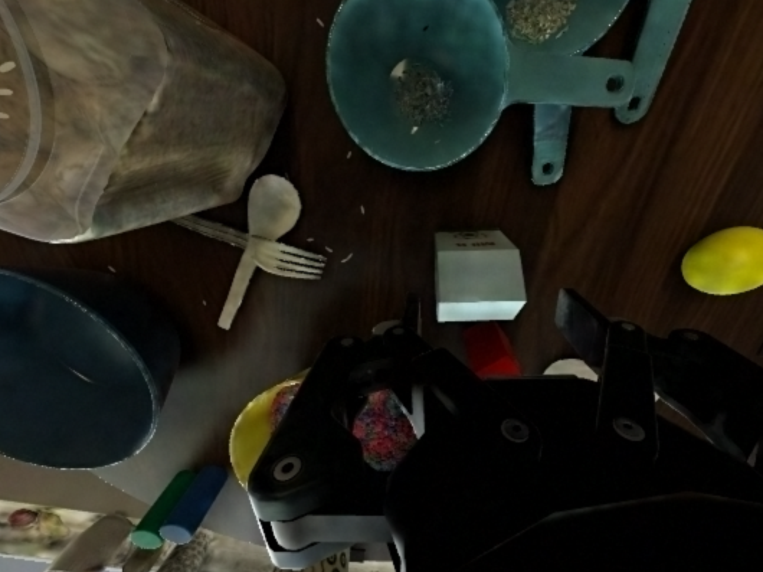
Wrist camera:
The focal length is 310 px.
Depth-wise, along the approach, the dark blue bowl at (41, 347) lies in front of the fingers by 76 mm.
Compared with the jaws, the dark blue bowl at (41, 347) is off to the left.
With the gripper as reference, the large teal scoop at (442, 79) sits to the left.
